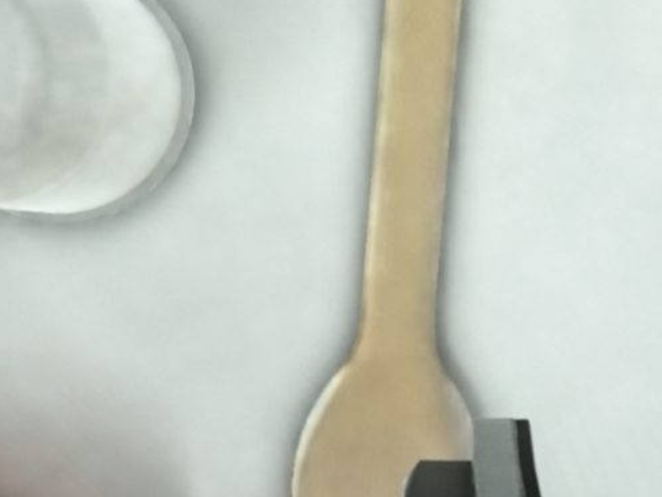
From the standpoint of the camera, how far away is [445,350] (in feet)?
0.89

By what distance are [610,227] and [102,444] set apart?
10.0 centimetres

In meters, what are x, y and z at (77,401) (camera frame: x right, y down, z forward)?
(-0.046, 0.027, 0.276)

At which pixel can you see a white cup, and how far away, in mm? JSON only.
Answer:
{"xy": [48, 81], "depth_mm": 204}

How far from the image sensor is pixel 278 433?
27.4 cm

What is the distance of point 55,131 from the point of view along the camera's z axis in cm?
21.1

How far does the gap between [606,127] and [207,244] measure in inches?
2.95

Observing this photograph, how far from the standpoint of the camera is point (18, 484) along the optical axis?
0.909ft

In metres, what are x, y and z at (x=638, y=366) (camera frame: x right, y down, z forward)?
(0.055, 0.021, 0.269)

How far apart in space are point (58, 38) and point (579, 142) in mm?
102

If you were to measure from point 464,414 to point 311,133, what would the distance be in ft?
0.19

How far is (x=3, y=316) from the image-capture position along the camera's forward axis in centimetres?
27.5

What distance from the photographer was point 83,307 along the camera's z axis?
0.901 feet

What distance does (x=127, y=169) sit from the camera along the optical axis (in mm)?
252

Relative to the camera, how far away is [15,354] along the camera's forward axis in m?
0.28
